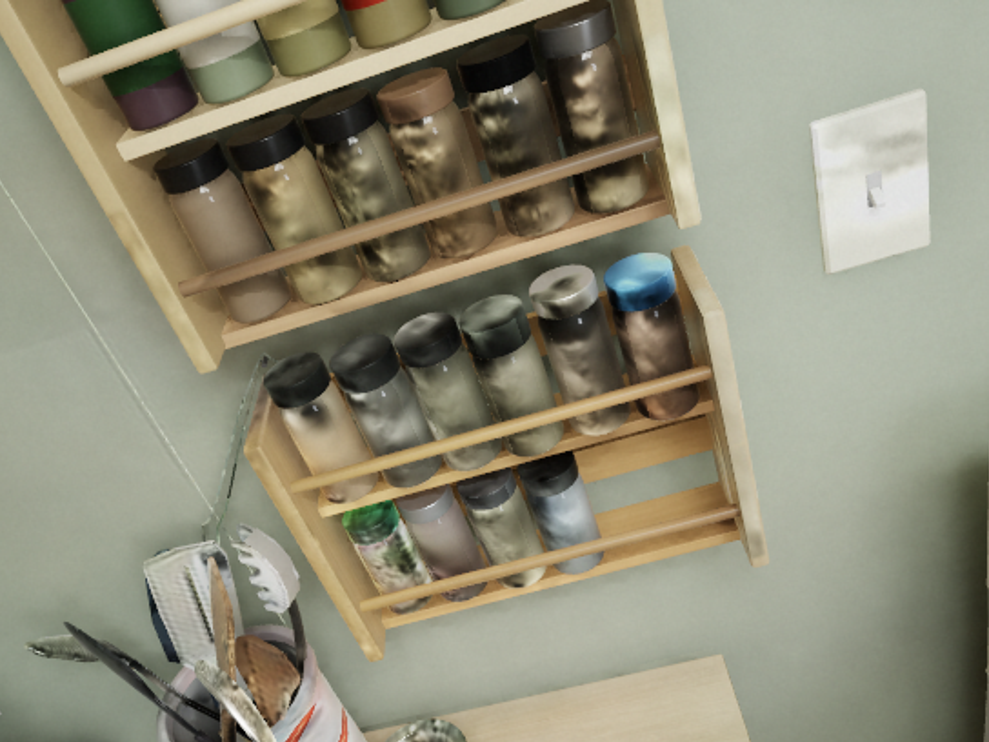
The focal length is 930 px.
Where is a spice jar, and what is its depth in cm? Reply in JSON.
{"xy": [448, 150], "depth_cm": 53.8}
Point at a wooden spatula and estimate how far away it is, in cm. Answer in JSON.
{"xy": [228, 648], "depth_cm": 69.6}
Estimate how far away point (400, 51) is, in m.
0.503
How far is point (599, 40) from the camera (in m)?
0.504
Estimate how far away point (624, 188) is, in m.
0.551
